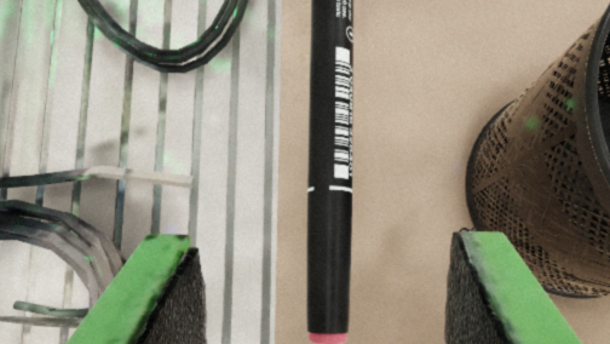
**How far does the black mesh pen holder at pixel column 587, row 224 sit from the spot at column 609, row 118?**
Approximately 0.104 meters.

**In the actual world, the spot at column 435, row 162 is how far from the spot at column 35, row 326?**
Straight line: 0.283 meters.

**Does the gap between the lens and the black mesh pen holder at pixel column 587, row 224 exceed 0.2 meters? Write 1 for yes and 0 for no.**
0

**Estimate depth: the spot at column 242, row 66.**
I'd say 0.367 meters.

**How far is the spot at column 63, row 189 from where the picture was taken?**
I'd estimate 0.355 meters.

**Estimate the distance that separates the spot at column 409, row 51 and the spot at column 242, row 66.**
I get 0.181 meters.

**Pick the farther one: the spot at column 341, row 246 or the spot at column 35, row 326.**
The spot at column 35, row 326.

